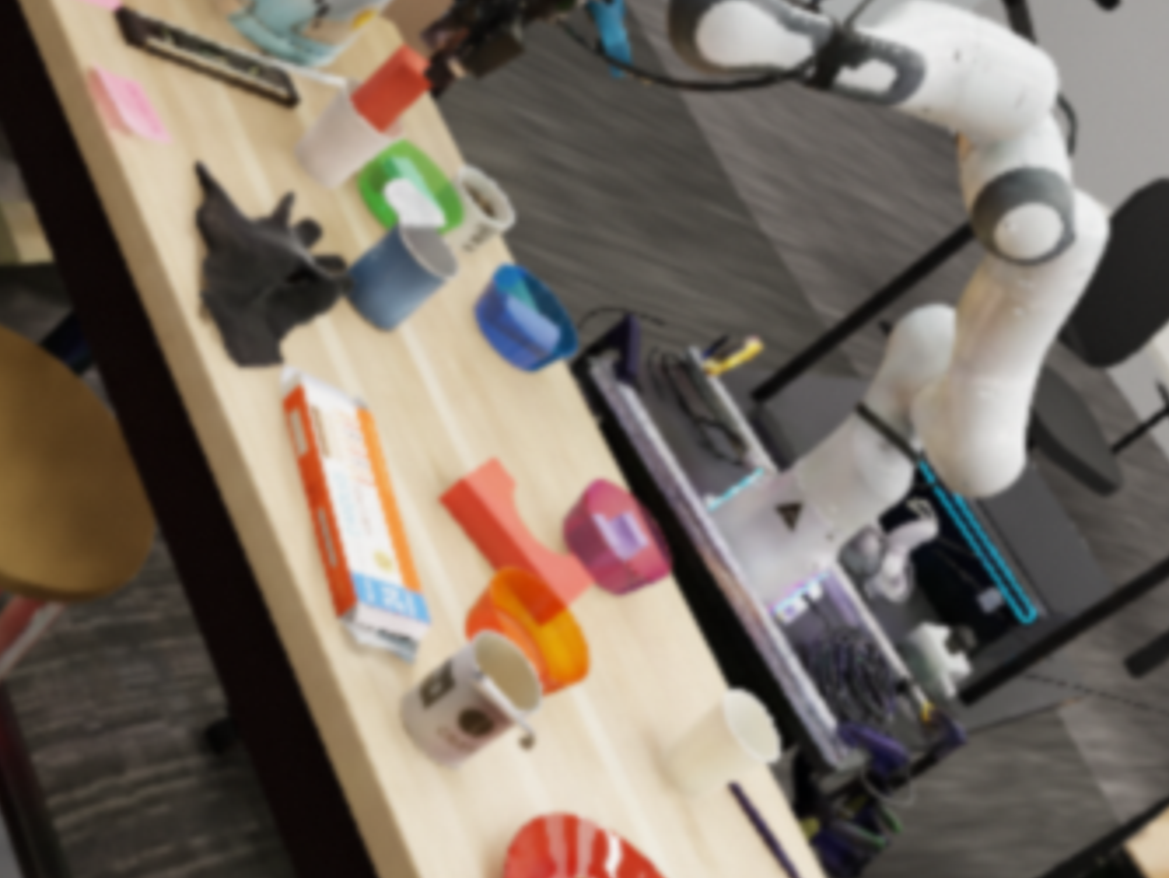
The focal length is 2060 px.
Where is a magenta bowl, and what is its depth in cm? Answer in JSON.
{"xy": [586, 543], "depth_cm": 196.9}
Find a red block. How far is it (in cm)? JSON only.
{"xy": [390, 85], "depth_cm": 199.0}
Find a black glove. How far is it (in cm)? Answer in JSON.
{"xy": [267, 316], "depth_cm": 180.7}
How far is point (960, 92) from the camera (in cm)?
198.4
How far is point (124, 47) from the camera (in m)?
1.917
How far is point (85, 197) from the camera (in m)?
1.833
